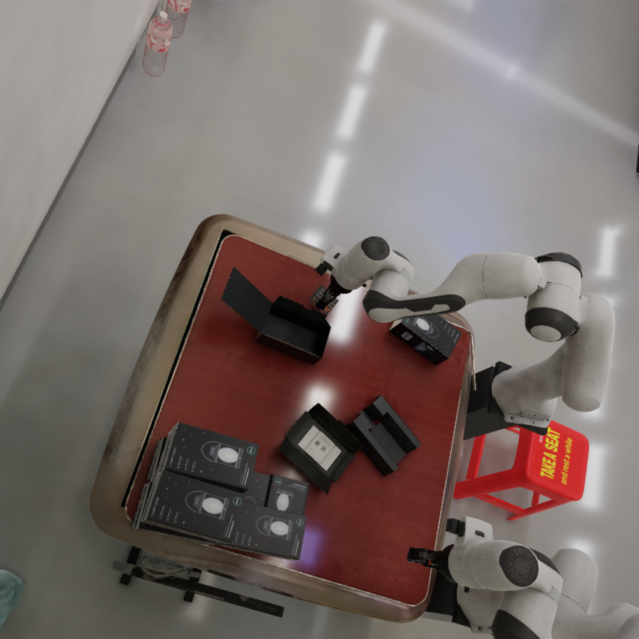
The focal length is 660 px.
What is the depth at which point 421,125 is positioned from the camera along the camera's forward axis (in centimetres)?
333.2

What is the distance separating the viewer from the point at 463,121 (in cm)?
344.4

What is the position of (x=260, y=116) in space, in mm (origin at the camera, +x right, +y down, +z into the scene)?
(-271, -927, 3001)

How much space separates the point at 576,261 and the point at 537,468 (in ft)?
3.724

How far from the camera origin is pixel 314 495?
1.734 m

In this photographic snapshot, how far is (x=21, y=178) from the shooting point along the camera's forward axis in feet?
6.338

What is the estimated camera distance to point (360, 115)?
3.212m

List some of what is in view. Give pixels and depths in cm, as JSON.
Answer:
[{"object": "small white card", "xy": [319, 452], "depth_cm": 176.7}, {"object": "open black box", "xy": [302, 338], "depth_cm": 186.6}, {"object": "red plastic stool", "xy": [537, 461], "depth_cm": 241.6}]

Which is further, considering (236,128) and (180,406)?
(236,128)

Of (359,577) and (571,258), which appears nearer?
(571,258)

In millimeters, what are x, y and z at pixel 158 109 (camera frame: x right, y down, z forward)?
(-690, -901, 2826)

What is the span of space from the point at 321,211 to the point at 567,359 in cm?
154.4

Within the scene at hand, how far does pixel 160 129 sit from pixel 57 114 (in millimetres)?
791

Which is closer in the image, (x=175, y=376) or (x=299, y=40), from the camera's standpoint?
(x=175, y=376)

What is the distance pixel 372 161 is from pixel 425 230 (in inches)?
16.42

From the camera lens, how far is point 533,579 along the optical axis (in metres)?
1.153

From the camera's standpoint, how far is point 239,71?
303.8 centimetres

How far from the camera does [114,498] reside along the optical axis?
1.572 metres
